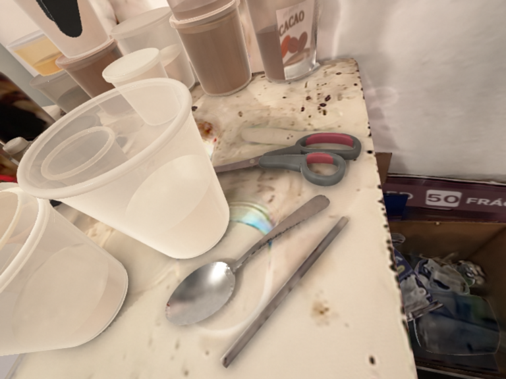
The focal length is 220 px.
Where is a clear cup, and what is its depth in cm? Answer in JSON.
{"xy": [130, 134], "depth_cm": 19.7}
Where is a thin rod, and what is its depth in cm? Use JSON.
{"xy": [241, 343], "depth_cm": 15.6}
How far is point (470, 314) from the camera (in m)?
0.575
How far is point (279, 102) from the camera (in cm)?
34.5
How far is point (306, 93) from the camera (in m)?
0.343
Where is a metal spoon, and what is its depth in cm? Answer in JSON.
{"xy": [193, 306], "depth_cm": 18.1}
